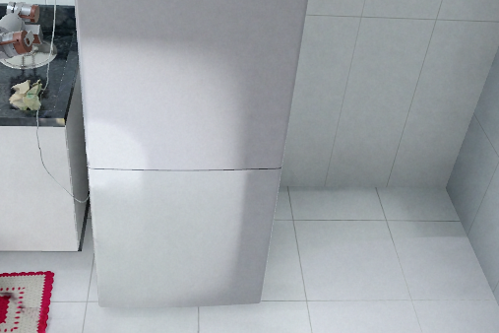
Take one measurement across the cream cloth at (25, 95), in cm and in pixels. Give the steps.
Actual size ≈ 11.3 cm
Opposite edges: (25, 80), (25, 110)
Apparent size = 110 − 80 = 30 px
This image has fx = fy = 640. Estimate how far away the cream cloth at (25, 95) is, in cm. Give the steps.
Distance = focal length × actual size ÷ apparent size = 640 × 11.3 ÷ 30 = 241.1 cm
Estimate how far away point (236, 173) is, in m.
2.329
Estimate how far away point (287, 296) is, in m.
2.915
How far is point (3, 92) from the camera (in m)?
2.463
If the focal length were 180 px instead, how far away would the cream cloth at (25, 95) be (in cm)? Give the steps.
Distance = focal length × actual size ÷ apparent size = 180 × 11.3 ÷ 30 = 67.8 cm
